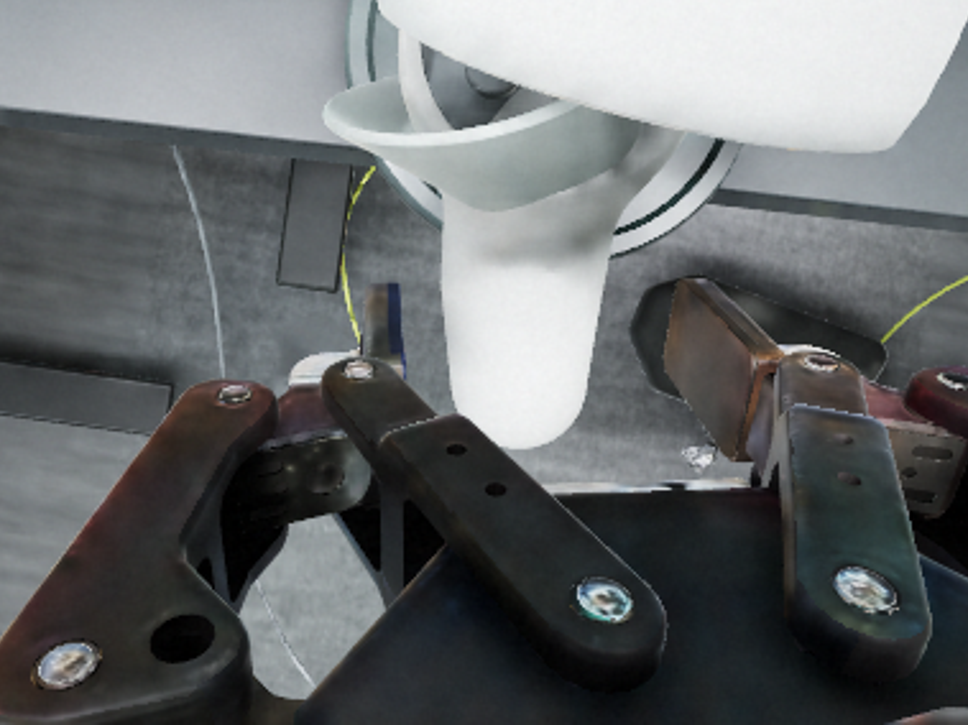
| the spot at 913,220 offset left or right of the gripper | 131 millimetres to the right |
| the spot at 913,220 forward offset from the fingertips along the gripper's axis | 68 millimetres |
